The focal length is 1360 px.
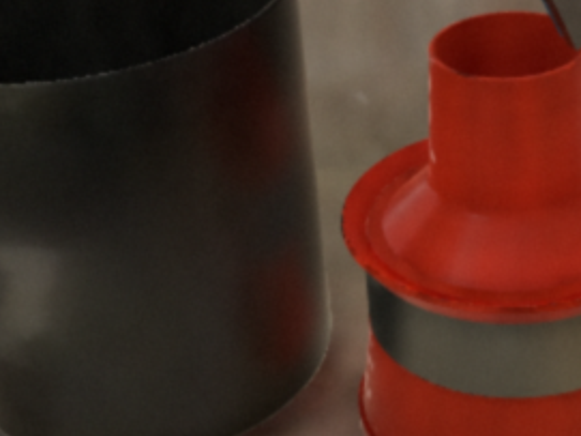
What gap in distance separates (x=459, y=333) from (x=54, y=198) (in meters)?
0.123

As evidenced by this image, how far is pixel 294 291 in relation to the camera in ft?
1.475

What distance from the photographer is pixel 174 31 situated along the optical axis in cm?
50.7

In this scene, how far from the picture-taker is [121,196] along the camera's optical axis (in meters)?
0.393

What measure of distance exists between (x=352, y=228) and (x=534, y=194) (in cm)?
6.0

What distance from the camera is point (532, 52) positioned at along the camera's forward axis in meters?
0.408

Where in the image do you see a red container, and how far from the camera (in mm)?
[539,241], 386 mm

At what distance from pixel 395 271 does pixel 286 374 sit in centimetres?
7.8

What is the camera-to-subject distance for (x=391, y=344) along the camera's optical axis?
0.414 metres

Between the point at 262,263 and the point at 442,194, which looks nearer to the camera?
the point at 442,194

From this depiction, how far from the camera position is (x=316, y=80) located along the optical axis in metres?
0.625

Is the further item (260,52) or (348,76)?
(348,76)

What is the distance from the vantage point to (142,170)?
39.1 cm

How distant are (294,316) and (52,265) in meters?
0.089

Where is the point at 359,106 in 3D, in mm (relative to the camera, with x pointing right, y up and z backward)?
(31, 51, -620)

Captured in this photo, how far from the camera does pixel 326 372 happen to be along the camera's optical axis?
19.34 inches

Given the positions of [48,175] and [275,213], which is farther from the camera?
[275,213]

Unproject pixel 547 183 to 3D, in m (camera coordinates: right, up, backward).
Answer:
(0.072, 0.010, -0.384)

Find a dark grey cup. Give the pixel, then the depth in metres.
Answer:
[116,108], 0.379 metres
